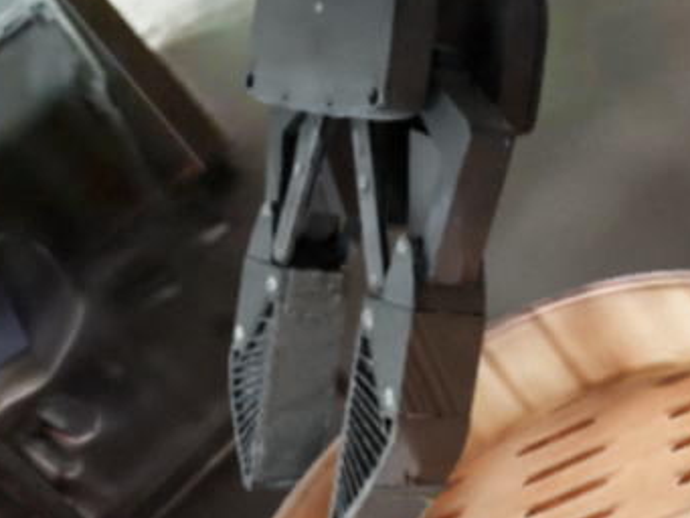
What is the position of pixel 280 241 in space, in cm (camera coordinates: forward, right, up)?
(43.0, -2.0, 0.5)

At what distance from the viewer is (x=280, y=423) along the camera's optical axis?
436 millimetres

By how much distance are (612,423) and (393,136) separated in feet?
0.36

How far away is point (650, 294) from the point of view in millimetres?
401

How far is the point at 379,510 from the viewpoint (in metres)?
0.39

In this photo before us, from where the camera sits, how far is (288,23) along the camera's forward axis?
0.41 meters

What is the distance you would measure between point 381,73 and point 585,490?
139 millimetres

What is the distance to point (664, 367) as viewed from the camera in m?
0.42

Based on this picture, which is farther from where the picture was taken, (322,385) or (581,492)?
(322,385)

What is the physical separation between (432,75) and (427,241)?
4.5 cm

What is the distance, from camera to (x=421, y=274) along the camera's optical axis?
374 millimetres

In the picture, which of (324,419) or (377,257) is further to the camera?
(324,419)

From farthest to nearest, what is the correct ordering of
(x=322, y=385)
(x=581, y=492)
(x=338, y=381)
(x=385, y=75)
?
(x=338, y=381)
(x=322, y=385)
(x=581, y=492)
(x=385, y=75)

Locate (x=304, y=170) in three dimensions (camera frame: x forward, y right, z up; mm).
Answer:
(417, -12, 26)

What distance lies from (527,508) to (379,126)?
4.82 inches

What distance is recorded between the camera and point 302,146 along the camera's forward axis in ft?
1.37

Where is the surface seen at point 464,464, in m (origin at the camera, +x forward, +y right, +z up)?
(0.447, 0.038, -0.066)

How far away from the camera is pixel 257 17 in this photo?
42.3 cm

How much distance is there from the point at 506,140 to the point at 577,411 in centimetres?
10.6

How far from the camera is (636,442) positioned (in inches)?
16.12

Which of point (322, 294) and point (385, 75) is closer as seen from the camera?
point (385, 75)

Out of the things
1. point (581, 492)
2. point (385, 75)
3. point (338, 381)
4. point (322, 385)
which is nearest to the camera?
point (385, 75)

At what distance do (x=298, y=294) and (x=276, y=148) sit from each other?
48 mm
